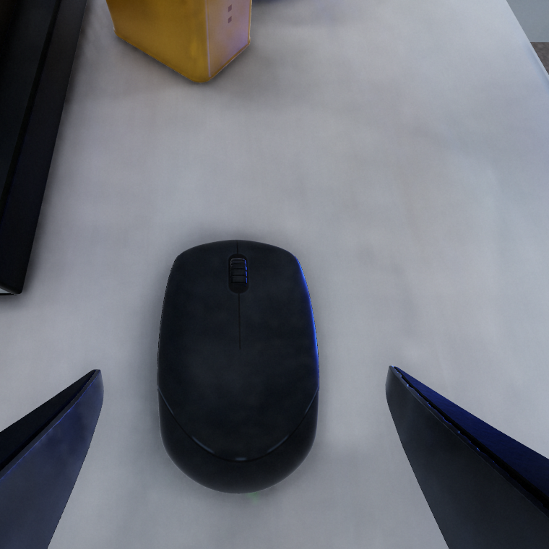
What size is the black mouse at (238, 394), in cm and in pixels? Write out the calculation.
Actual span ≈ 9.3 cm
Endpoints: (238, 240), (238, 494)
Span in pixels = 494 - 240 = 254 px
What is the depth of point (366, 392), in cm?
14.1
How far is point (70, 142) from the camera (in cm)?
18.5
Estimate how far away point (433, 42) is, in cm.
23.0
